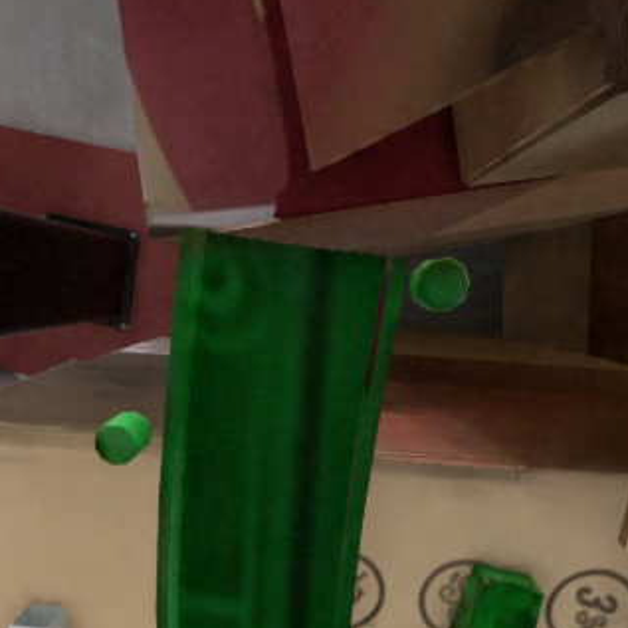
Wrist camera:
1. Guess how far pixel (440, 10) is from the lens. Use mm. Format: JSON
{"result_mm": 129}
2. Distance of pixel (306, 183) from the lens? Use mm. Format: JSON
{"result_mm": 243}
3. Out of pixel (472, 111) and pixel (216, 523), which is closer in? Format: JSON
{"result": "pixel (216, 523)"}
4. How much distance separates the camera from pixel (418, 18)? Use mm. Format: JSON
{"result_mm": 136}
